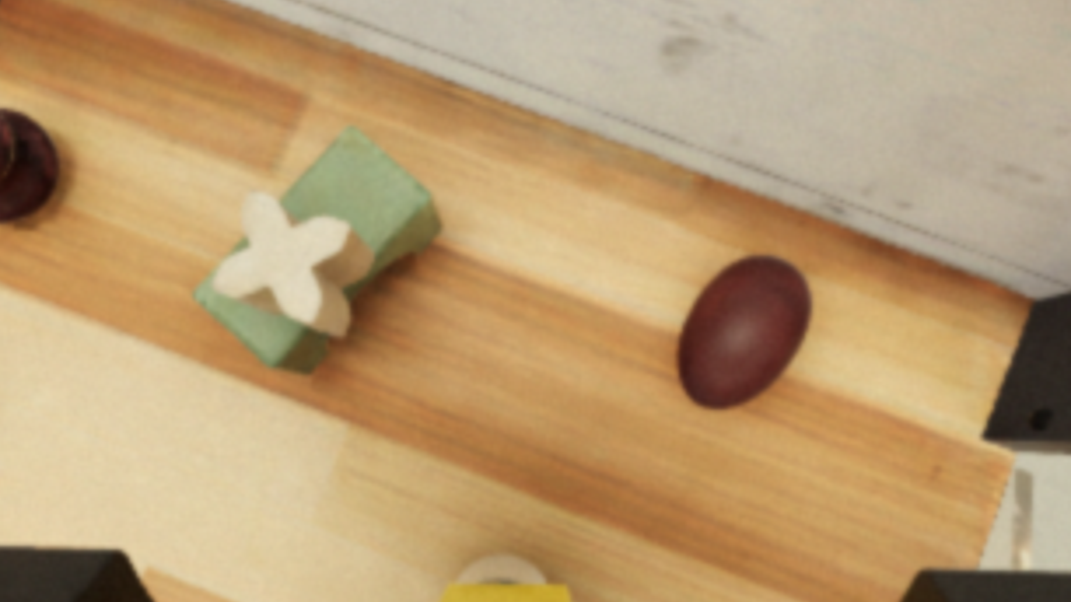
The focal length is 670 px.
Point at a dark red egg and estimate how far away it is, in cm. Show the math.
Pixel: (733, 358)
Edges: (683, 391), (801, 273)
Span in the image = sqrt((801 - 683)^2 + (391 - 273)^2) = 167 px
Actual span: about 4.6 cm
Distance = focal length * actual span / span in the image = 670 * 4.6 / 167 = 18.5 cm
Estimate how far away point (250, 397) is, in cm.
19.9
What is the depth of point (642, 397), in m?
0.197
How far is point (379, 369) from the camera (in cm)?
19.9
